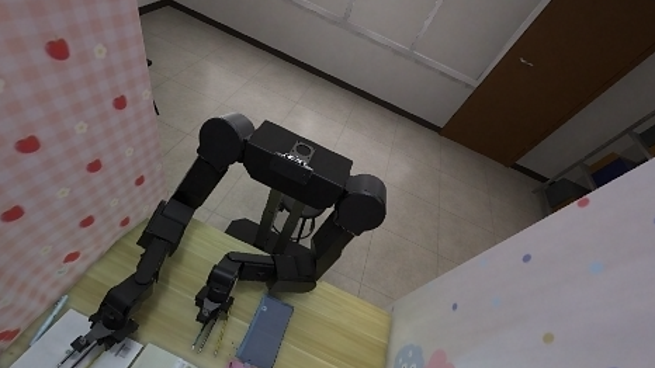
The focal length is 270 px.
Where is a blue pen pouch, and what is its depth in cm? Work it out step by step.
Pixel: (270, 316)
Edge pixels: (248, 367), (275, 299)
Size in the image = sqrt((275 - 248)^2 + (367 - 299)^2) = 73 px
Actual size: about 23.0 cm
Distance from the camera = focal length * actual size / size in the image = 270 * 23.0 / 73 = 85.1 cm
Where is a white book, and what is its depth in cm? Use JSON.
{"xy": [52, 350], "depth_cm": 72.3}
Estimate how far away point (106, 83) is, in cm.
59.7
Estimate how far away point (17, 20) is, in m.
0.42
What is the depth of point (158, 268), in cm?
73.2
